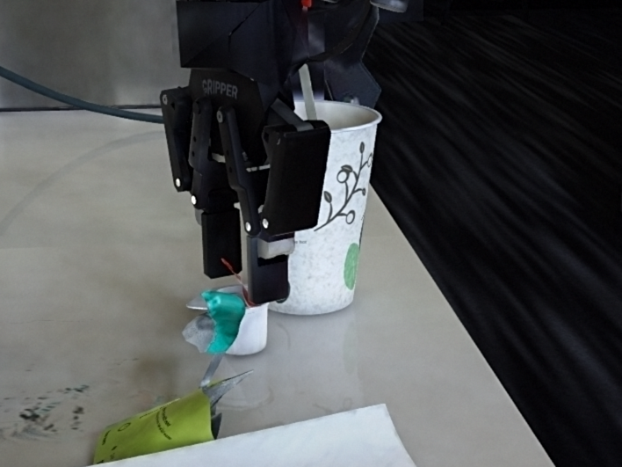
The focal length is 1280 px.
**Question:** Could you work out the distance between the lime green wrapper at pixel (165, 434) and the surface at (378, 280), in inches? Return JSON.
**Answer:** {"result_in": 11.1}

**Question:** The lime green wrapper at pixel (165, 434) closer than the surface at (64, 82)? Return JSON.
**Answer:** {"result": true}

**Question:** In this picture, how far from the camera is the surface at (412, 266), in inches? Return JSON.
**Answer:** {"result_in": 33.3}

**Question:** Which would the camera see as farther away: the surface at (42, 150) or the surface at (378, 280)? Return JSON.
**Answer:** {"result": "surface at (42, 150)"}

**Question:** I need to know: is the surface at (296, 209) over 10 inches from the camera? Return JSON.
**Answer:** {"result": true}

